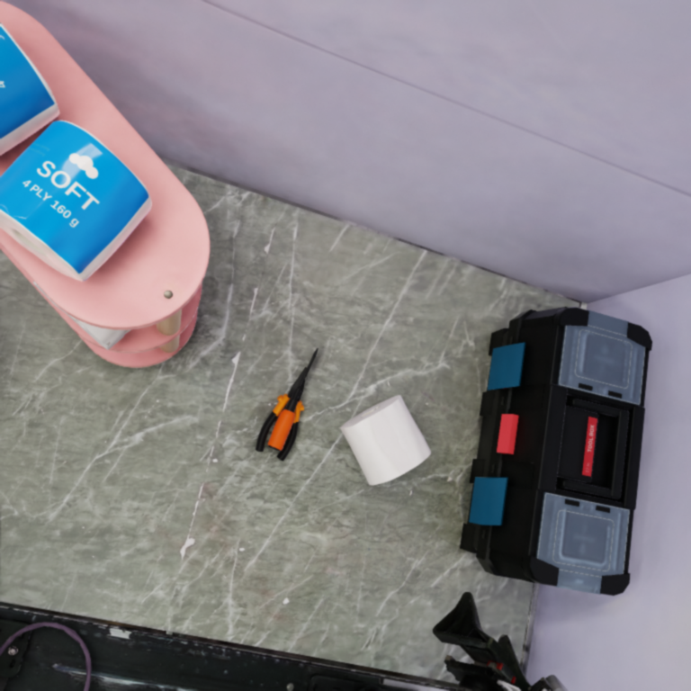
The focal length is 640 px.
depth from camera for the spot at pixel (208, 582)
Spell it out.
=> nine hundred sixty-nine millimetres
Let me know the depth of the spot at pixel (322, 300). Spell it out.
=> one thousand eighty-four millimetres
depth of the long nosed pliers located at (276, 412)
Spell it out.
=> one thousand eighteen millimetres
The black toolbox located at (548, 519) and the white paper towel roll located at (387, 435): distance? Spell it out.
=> two hundred fifty-six millimetres
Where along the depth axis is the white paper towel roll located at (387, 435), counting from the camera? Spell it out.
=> nine hundred sixty-six millimetres
